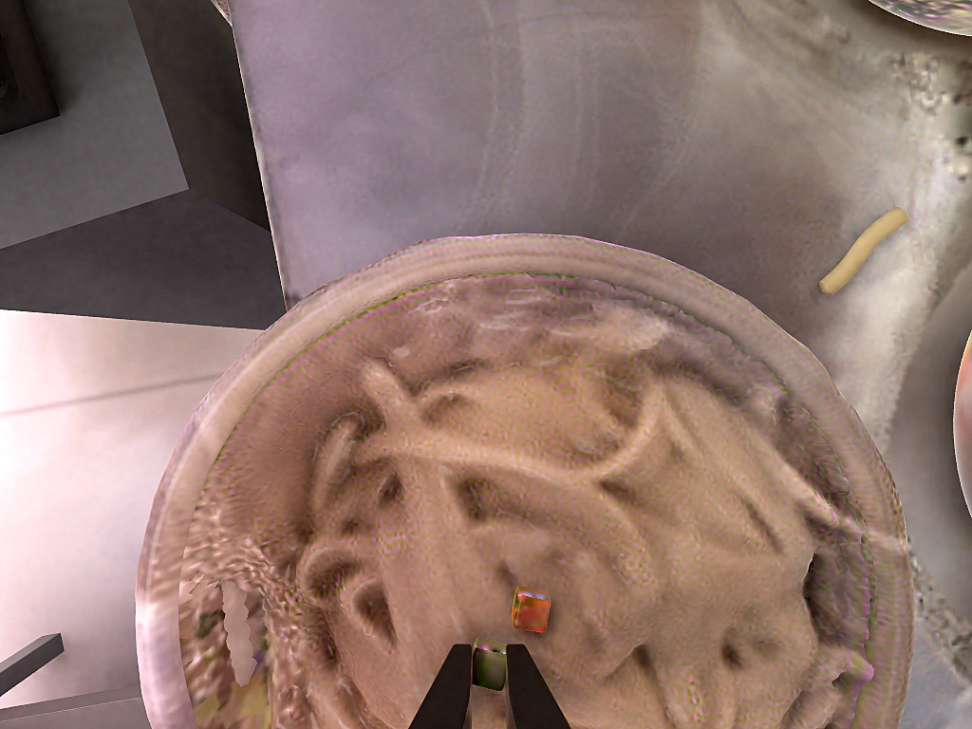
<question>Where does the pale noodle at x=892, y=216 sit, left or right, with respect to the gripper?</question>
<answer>Right</answer>
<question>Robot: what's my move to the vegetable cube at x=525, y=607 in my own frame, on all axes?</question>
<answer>0.9 cm to the right, 0.7 cm up and 0.9 cm forward</answer>
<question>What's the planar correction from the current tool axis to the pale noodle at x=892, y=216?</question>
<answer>15.0 cm to the right and 9.2 cm up</answer>
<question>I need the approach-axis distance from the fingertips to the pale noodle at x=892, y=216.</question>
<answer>10.8 cm</answer>
